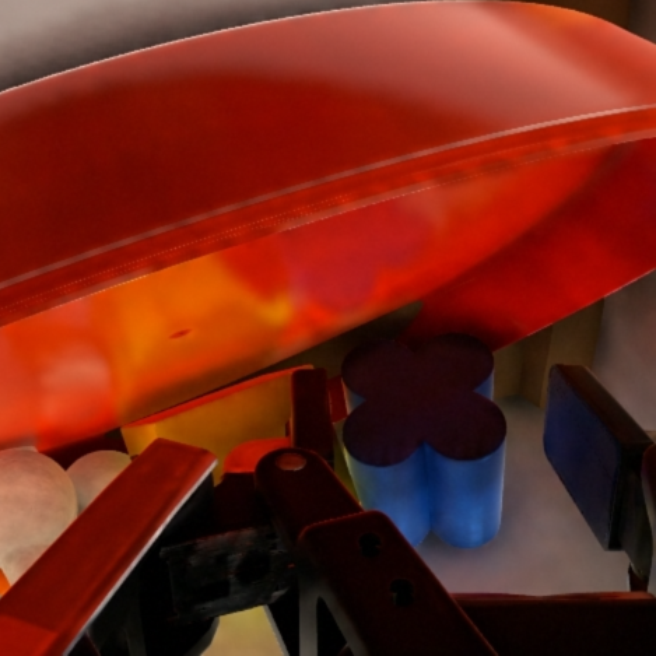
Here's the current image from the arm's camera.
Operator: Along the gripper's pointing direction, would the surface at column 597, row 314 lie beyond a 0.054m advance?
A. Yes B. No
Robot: B
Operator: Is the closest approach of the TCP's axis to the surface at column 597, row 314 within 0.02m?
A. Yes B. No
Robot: B
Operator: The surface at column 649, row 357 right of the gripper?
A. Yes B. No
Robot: A
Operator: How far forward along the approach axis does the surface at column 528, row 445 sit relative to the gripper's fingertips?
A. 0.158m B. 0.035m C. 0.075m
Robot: B
